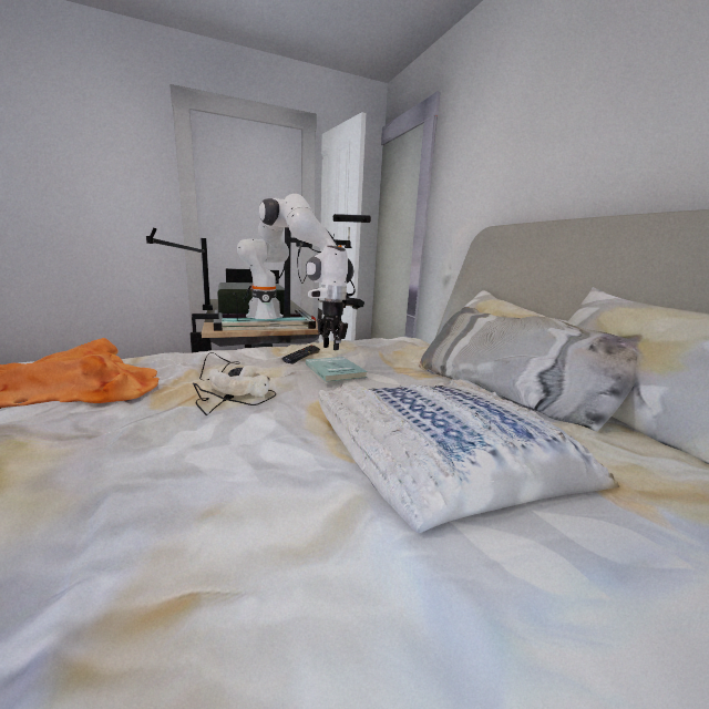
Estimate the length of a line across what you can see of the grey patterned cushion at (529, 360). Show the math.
Actual span: about 64.0 cm
Edges: (437, 334), (630, 390)
Apparent span = sqrt((630 - 437)^2 + (390 - 334)^2) = 201 px
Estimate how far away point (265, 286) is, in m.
1.750
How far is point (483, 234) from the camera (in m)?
1.952
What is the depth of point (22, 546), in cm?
53.7
